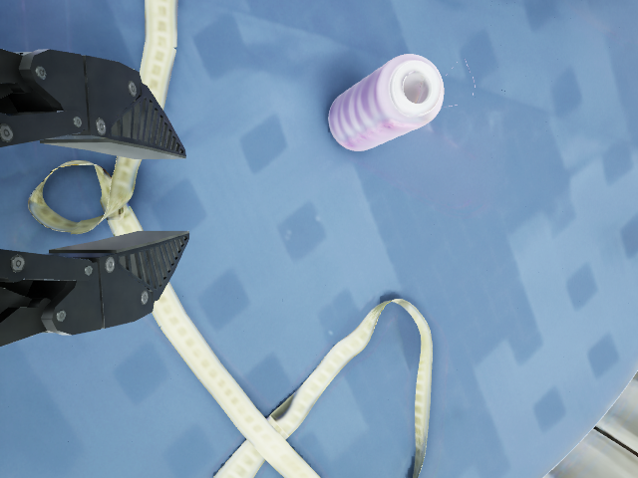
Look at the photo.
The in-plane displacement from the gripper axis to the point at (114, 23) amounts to 0.064 meters left and 0.116 meters up.
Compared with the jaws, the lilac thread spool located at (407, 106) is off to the right.
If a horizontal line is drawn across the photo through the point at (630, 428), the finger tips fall above it.
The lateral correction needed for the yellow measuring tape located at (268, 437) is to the right.
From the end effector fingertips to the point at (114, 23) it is 0.155 meters.
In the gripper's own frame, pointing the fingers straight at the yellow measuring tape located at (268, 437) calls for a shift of 0.035 meters right and 0.196 meters down.
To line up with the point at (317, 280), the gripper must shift right.
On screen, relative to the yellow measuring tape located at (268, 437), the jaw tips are higher.
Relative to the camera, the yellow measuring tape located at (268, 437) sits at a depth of 0.317 meters.
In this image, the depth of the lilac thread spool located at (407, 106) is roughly 0.211 meters.
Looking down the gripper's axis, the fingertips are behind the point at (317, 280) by 0.117 meters.
